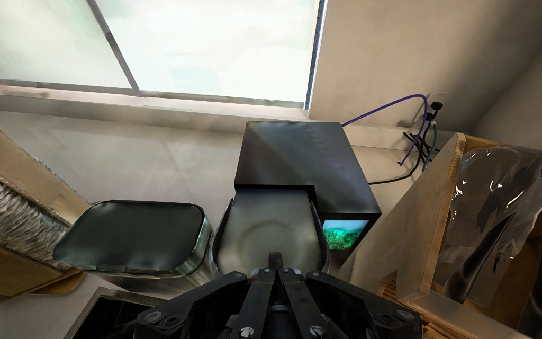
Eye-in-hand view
Prompt: The dark lidded bin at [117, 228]: how far in front of the fingers, along the direction the hand points?
Response: The forward offset of the dark lidded bin from the gripper's fingertips along the gripper's axis is 175 mm.

Prompt: Point [305, 190]: how far in front of the fingers, along the direction the hand points?
Response: The forward offset of point [305, 190] from the gripper's fingertips along the gripper's axis is 110 mm.

Prompt: Point [273, 148]: how far in front of the fingers, along the direction the hand points?
Response: The forward offset of point [273, 148] from the gripper's fingertips along the gripper's axis is 162 mm.

